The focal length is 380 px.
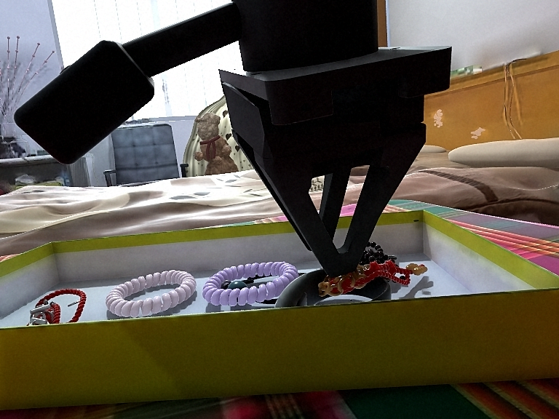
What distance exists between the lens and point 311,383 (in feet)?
0.443

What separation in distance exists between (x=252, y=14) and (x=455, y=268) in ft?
0.585

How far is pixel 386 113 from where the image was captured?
141 mm

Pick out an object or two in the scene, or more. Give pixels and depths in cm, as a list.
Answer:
- lavender spiral hair tie [215, 283]: 22.1 cm
- red braided cord accessory [338, 282]: 19.1 cm
- white spiral hair tie [116, 297]: 21.9 cm

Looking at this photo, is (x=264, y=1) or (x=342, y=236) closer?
(x=264, y=1)

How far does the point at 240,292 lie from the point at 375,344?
90 millimetres

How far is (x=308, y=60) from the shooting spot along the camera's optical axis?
0.133 metres

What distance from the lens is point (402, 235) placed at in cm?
27.8

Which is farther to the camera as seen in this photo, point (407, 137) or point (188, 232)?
point (188, 232)

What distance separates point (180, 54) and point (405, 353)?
0.134 meters

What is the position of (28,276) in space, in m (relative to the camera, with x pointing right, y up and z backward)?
(-0.174, -0.046, -0.260)

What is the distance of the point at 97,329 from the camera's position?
13.3 cm

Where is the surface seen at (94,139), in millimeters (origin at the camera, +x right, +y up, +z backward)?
(-63, 24, -128)

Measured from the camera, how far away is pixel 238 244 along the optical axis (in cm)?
28.5

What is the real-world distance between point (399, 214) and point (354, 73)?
0.589ft

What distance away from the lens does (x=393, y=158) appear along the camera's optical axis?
5.91 inches

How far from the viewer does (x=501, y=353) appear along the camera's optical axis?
129mm
